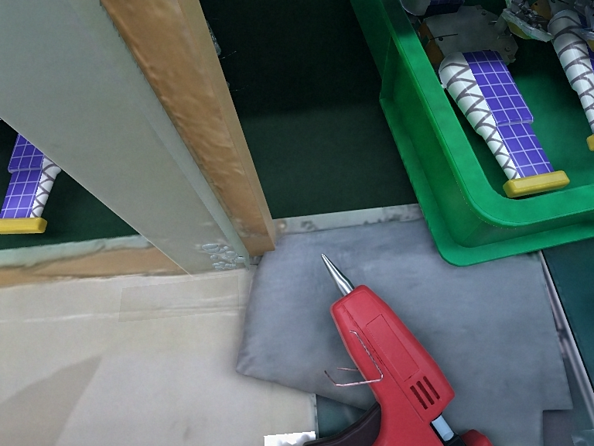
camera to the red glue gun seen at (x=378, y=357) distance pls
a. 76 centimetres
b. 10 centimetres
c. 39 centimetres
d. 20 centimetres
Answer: d
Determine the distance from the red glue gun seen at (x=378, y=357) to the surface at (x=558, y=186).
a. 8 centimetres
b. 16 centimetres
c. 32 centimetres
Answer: b
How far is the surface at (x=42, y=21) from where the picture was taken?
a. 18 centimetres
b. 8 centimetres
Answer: b
